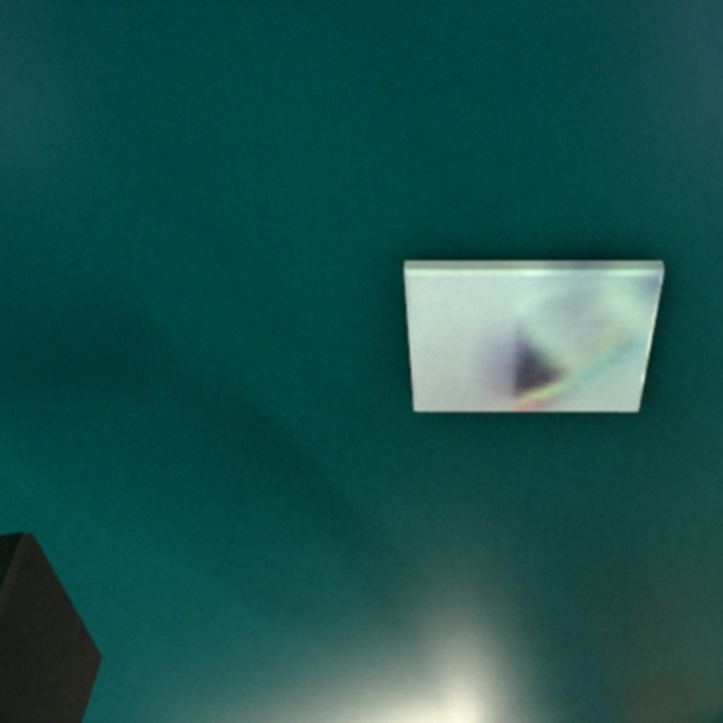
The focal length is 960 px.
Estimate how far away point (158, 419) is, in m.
0.15
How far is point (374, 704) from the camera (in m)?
0.22
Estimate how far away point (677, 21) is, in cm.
10.4
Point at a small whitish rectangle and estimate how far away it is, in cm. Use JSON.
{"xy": [576, 318], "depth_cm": 13.1}
